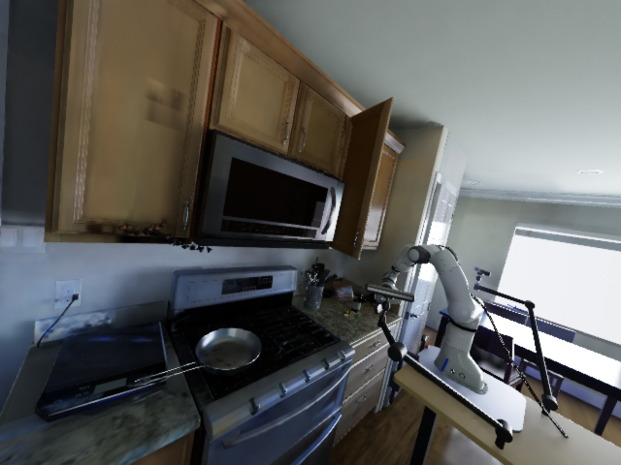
In terms of distance to the camera, between the tall cabinet door at <147, 183> and the stove grate at <267, 362> the larger belongs to the stove grate.
The microwave door at <263, 194> sits 94 centimeters from the camera.
As the crow flies, the microwave door at <263, 194> to the oven door at <321, 394> is 90 centimeters.
The depth of point <448, 18> is 83 centimeters.
The camera sees the oven door at <321, 394> at a depth of 91 centimeters.
Relative to the camera, point <479, 343> is deeper than point <178, 435> by 127 centimeters.
